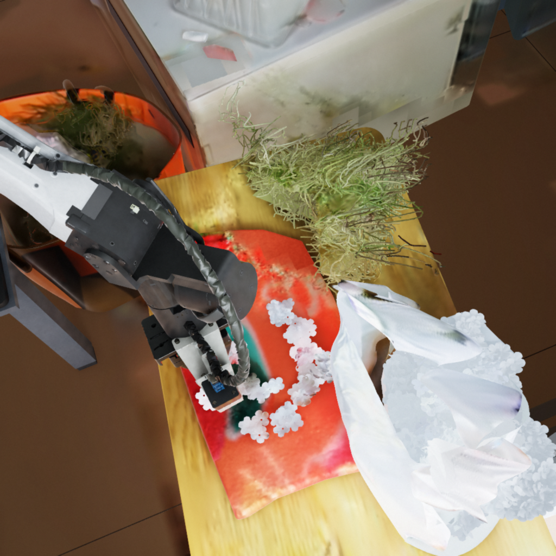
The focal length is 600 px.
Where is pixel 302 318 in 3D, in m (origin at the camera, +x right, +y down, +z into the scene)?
(0.031, 0.053, 0.780)

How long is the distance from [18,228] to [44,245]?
8.30 inches

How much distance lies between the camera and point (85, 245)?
1.715 feet

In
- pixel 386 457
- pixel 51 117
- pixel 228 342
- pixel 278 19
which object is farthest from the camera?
pixel 51 117

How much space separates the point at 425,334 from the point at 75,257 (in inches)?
28.43

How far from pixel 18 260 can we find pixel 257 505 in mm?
654

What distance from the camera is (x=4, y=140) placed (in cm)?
47.5

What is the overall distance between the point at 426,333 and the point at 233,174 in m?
0.443

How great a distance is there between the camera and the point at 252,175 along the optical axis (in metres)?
0.881

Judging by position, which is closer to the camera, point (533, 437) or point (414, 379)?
point (533, 437)

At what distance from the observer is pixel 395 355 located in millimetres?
692

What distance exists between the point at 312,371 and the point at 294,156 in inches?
11.48

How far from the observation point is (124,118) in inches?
48.20

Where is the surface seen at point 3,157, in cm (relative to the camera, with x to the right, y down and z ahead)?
(-22.3, -9.8, 48.6)

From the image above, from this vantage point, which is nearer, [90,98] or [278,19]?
[278,19]

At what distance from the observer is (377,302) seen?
0.591 m

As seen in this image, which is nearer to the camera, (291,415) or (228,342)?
(228,342)

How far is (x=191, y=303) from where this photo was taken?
0.561 meters

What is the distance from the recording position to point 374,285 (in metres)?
0.642

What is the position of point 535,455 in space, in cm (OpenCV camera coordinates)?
(26.2, 18.2, 61.2)

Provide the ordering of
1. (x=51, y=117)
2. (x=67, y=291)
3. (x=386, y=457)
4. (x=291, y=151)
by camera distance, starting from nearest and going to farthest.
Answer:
(x=386, y=457), (x=291, y=151), (x=67, y=291), (x=51, y=117)

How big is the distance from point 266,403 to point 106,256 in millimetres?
312

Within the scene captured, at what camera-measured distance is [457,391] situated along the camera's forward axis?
0.613m
